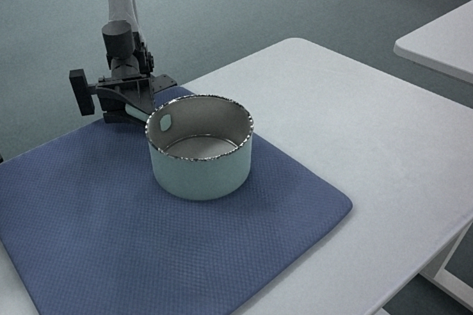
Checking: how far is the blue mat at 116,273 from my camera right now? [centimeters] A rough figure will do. 54
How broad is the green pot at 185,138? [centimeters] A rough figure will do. 16
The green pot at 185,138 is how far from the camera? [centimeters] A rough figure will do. 74
